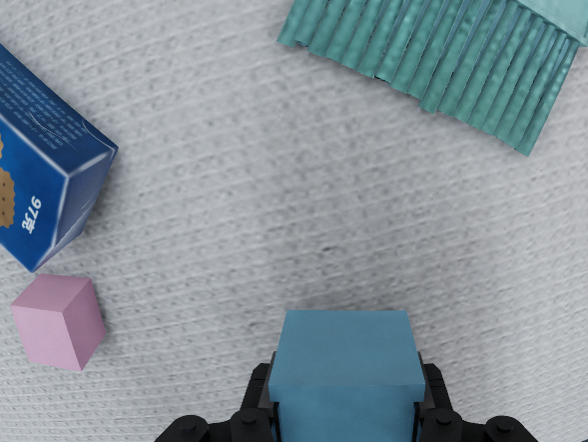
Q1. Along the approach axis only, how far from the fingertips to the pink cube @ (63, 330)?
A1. 10 millimeters

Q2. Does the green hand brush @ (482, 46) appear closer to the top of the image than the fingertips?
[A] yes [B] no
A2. A

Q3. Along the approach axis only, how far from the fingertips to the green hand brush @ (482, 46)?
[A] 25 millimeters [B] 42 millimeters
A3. B

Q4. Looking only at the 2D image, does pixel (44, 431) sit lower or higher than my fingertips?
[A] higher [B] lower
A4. B

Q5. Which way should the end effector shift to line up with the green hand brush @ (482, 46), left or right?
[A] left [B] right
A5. B

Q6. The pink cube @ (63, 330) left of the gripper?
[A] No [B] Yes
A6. B

